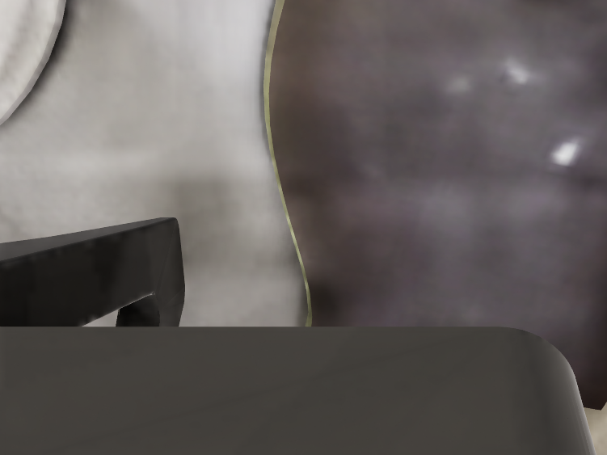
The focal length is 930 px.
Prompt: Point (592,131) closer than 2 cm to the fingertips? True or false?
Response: false

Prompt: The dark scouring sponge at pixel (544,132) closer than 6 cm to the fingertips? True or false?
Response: true

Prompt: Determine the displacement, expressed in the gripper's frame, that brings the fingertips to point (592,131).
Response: 2.5 cm to the right, then 1.2 cm up, then 2.4 cm forward

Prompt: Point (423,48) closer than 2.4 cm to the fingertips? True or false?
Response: false

